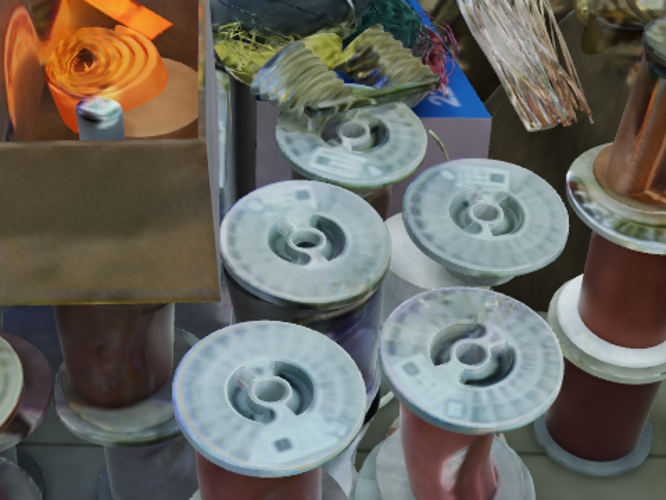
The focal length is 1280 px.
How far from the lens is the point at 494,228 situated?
1525 millimetres

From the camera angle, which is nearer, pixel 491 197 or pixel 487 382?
pixel 487 382

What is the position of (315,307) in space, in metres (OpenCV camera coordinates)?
(-0.019, 0.063, 1.412)

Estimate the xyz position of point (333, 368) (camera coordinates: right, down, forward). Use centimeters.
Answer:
(0.1, 12.4, 134.3)

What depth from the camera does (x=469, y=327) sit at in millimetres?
1406

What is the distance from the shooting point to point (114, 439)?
5.101 feet

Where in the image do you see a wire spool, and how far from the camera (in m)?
(638, 256), 1.570 m

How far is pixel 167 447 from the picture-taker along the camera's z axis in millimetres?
1613

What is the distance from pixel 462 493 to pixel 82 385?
0.47 metres

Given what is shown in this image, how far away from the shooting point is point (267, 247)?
4.799 feet

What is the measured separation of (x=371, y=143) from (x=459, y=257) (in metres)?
0.25

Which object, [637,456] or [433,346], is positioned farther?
[637,456]

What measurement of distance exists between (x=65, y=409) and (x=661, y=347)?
0.77m

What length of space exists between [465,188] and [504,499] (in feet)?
1.23

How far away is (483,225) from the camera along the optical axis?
1.52m

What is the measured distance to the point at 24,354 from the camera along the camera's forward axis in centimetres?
164.6

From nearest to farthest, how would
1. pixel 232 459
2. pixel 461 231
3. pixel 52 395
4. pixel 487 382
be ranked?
pixel 232 459, pixel 487 382, pixel 461 231, pixel 52 395

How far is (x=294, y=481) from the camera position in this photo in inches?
51.90
